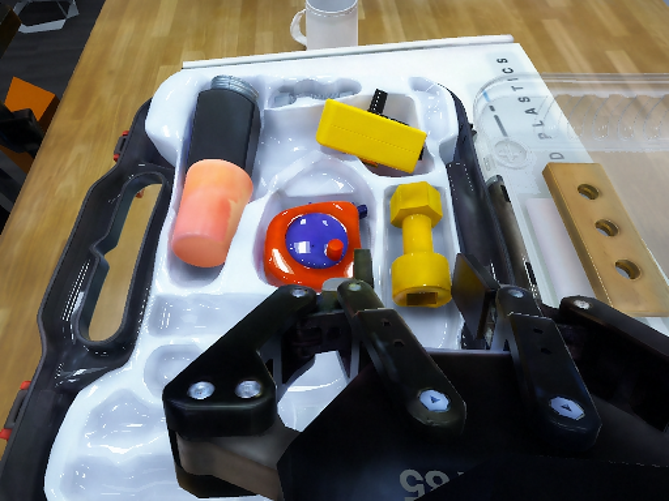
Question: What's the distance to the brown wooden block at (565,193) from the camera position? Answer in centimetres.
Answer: 25.7 centimetres

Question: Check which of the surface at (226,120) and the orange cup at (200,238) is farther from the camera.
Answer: the surface at (226,120)

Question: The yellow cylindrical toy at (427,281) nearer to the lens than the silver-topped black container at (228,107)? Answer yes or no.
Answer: yes

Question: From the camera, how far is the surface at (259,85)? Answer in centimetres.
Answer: 26.6 centimetres

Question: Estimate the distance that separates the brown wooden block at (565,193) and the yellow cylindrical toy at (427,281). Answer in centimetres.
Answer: 15.2 centimetres

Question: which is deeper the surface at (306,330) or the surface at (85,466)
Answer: the surface at (85,466)

